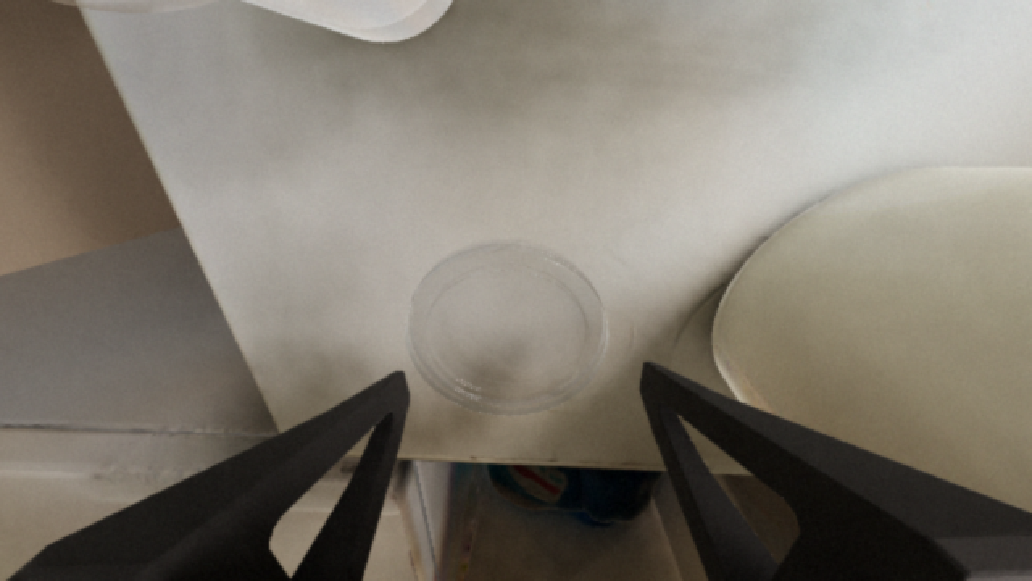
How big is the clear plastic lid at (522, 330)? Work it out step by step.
Actual span ≈ 12.0 cm
Endpoints: (405, 330), (607, 330)
Apparent span = 607 − 405 = 202 px
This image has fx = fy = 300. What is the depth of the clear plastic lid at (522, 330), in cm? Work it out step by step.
Depth = focal length × actual span / apparent span = 300 × 12.0 / 202 = 17.8 cm
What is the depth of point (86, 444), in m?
0.299
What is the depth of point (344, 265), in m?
0.178
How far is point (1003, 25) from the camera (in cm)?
12.3
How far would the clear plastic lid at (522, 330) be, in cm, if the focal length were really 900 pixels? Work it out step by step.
Depth = focal length × actual span / apparent span = 900 × 12.0 / 202 = 53.5 cm
